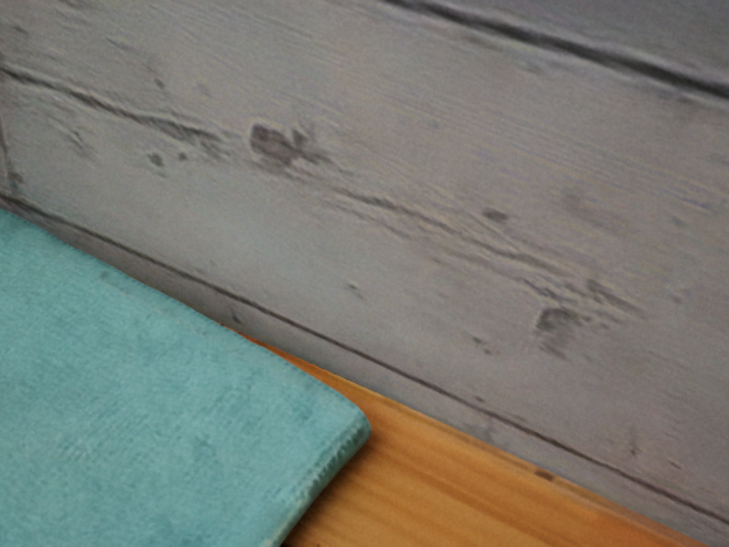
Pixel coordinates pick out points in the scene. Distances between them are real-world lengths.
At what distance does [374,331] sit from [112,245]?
93 mm

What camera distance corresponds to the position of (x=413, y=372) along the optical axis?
255 millimetres

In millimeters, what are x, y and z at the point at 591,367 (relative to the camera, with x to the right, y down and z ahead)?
(51, 21, 219)

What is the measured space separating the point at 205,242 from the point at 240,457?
65mm

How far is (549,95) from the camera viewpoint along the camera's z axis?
0.600 ft

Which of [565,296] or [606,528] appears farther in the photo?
[606,528]

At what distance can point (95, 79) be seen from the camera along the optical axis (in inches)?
10.13

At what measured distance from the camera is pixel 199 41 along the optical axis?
0.227 m

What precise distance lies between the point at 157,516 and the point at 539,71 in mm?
134

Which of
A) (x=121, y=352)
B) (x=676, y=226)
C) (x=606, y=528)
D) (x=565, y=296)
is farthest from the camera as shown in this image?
(x=121, y=352)

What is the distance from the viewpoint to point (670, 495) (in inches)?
9.00

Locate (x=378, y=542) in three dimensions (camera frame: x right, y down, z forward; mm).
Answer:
(3, 65, 235)

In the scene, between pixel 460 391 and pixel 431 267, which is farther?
pixel 460 391

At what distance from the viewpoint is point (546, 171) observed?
194mm

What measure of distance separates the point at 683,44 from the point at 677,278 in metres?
0.049

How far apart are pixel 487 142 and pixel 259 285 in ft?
0.312

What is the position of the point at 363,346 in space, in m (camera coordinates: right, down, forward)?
(0.000, 0.020, 0.260)

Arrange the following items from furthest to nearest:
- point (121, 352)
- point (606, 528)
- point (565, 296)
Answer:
point (121, 352), point (606, 528), point (565, 296)

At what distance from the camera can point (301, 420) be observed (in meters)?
0.244

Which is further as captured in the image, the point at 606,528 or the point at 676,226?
the point at 606,528

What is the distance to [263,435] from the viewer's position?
243 millimetres

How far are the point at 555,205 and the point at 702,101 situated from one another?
0.130 ft

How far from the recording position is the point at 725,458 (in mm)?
212
